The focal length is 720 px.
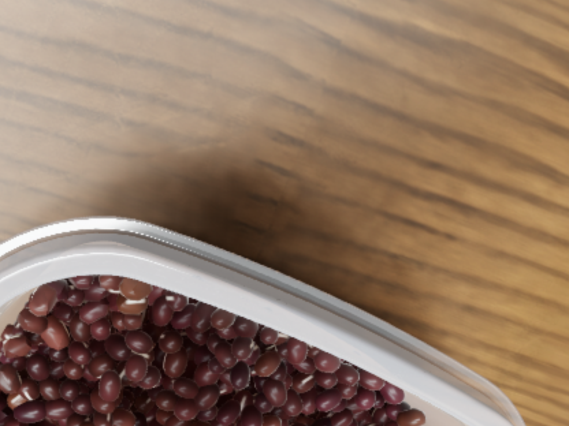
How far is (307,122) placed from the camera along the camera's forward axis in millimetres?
229

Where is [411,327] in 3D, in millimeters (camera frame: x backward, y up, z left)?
(-252, -39, -41)

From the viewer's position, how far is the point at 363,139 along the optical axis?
0.234 metres

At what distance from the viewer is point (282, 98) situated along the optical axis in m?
0.226

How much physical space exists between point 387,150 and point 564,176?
0.058m

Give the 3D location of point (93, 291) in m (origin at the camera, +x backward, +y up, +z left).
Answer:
(-0.185, -0.021, 0.051)

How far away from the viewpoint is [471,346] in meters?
0.258

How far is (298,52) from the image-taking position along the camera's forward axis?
0.736 feet

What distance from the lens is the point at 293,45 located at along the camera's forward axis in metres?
0.224

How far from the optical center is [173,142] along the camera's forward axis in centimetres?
22.2

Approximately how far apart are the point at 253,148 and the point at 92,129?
49mm

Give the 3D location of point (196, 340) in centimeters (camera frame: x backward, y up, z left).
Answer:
(-19.7, -3.6, 2.5)

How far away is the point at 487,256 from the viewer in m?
0.251

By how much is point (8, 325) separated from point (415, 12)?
147 millimetres

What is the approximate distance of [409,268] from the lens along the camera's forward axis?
24.7 cm
